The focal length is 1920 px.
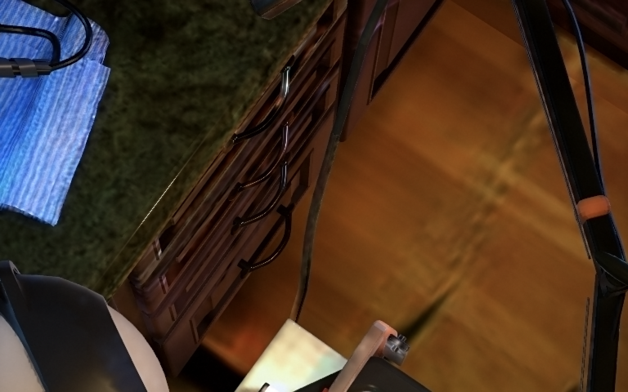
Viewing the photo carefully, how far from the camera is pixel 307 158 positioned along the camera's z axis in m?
2.12

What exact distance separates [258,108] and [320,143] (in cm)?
46.8

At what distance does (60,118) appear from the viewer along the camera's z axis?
147.4 centimetres

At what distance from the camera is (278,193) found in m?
1.93

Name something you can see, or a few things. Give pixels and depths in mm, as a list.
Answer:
- power cord [372,20]: 1660 mm

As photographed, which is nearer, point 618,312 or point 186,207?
point 618,312

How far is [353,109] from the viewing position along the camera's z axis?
220.1 centimetres

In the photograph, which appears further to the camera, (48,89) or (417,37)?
(417,37)

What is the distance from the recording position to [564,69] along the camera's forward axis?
142.8 centimetres

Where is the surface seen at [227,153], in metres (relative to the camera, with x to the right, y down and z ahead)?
(-0.076, -0.038, 1.680)

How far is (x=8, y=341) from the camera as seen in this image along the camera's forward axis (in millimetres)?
827

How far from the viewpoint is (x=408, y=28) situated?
220.6cm

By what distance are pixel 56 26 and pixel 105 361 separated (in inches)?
29.36

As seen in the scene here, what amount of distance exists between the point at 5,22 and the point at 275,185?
0.57 meters

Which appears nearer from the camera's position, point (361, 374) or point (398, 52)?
point (361, 374)

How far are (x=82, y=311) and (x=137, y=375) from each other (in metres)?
0.04

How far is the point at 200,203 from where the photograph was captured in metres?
1.68

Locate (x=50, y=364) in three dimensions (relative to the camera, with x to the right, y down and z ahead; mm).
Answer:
(-112, 72, 817)
